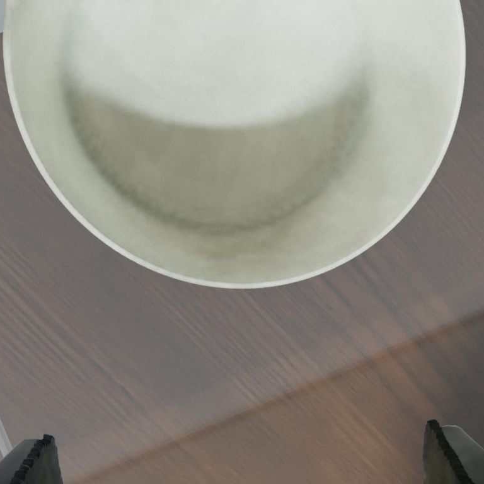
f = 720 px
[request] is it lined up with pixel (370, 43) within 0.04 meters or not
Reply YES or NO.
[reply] NO.
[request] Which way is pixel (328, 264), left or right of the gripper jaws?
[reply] right
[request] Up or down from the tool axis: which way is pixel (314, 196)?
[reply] down
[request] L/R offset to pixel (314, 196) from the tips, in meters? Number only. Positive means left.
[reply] -0.027
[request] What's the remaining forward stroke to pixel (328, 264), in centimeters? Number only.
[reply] 9.3
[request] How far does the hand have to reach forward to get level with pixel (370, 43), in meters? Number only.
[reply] 0.155
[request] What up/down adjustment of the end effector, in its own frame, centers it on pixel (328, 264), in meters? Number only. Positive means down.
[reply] 0.018
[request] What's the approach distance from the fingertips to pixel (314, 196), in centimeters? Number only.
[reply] 13.7
